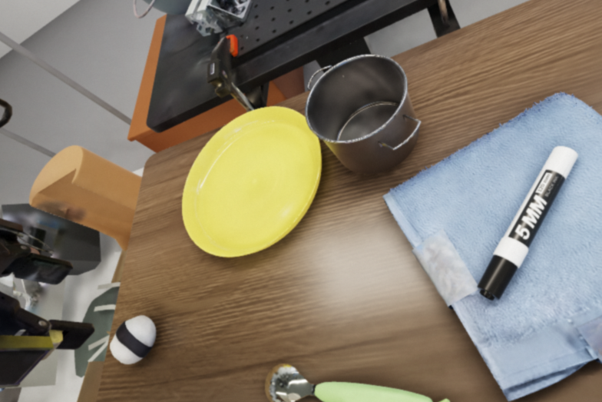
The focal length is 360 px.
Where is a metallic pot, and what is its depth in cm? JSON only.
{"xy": [348, 111], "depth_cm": 39.0}
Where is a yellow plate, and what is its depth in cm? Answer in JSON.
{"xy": [259, 171], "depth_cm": 41.2}
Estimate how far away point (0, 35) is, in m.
1.207
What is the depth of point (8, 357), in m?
0.214
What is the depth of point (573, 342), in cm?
21.5
